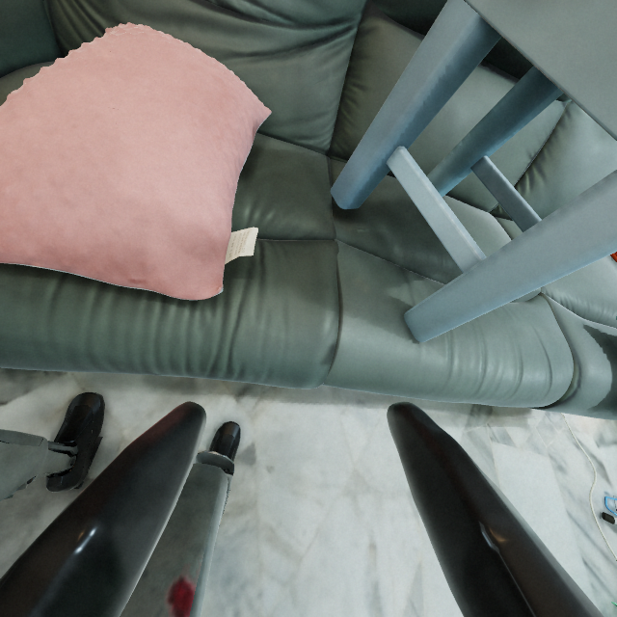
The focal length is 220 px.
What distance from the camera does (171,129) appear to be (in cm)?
24.9

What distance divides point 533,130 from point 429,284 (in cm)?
52.7

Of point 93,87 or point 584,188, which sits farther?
point 584,188

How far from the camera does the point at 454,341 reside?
37.8 centimetres

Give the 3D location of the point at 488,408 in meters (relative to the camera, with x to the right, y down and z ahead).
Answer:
(0.732, 0.406, 0.897)

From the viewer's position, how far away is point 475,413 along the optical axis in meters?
0.871

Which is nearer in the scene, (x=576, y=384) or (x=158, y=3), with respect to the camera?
(x=158, y=3)

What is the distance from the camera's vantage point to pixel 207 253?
253 millimetres

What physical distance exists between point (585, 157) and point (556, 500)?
46.08 inches

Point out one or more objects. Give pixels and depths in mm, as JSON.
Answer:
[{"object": "light blue chair", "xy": [576, 31], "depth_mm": 164}, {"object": "pink pillow", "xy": [175, 141], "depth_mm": 247}]

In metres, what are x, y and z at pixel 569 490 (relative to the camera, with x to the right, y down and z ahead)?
(1.022, 0.712, 0.863)

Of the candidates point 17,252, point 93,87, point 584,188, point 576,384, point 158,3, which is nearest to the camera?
point 17,252

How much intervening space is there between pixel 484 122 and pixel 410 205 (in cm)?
17.2

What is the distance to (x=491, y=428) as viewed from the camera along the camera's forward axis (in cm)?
86.5

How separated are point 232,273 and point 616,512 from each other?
1706 mm

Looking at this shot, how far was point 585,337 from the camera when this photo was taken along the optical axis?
498 mm

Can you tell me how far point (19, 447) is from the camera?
1.081 ft

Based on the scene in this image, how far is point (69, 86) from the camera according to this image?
0.229 meters
